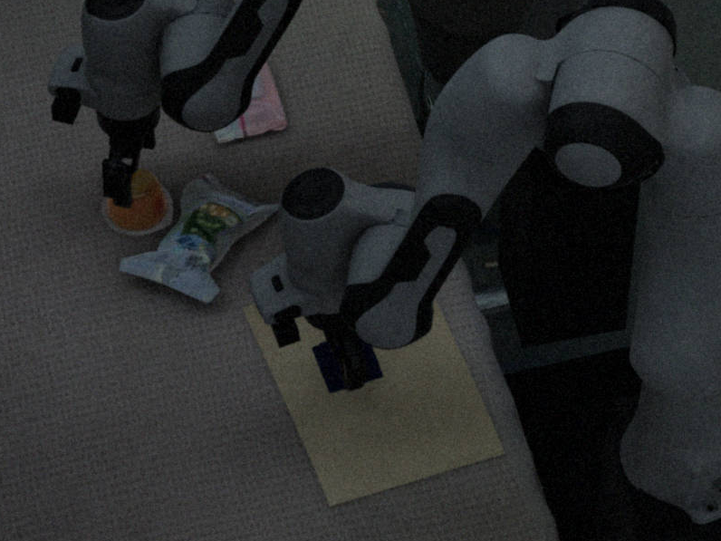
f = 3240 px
sensor-to-silver snack bag located at column 212, row 239 distance:
3.9 m
measured depth of the point at column 407, row 362:
3.8 m
the point at column 100, row 120 distance from lens:
3.8 m
distance camera to the point at column 463, row 410:
3.8 m
the point at column 202, row 43 distance from lens:
3.6 m
Euclidean distance the silver snack bag located at column 212, row 239 to the point at column 368, row 326:
0.5 m
the point at column 623, row 501 distance from the point at column 463, row 410:
0.2 m
d(the point at column 407, row 362, the point at column 100, row 120):
0.5 m
